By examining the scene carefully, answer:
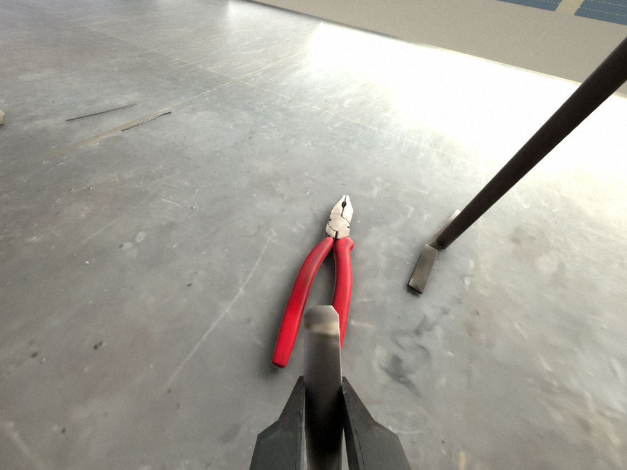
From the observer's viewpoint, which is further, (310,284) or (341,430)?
(310,284)

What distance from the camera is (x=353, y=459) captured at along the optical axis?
2.53 inches

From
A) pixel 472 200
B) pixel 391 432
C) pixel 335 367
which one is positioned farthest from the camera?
pixel 472 200

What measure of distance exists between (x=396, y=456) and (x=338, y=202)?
28.0 cm

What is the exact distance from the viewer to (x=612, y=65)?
5.57 inches

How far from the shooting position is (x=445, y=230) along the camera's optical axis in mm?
291

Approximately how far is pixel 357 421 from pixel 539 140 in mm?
248

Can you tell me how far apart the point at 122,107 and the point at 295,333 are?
1.798 feet

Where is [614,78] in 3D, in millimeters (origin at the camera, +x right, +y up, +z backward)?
(196, 103, -143)

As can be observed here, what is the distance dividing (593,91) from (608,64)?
0.015m

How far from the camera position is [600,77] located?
147 mm

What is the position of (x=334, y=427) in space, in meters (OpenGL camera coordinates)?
(0.008, -0.069, -0.082)

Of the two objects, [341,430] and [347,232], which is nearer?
[341,430]

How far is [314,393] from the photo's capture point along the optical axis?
0.086 meters

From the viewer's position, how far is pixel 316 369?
88 millimetres

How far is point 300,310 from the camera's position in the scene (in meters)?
0.222

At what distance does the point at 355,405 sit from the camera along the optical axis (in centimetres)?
7.6
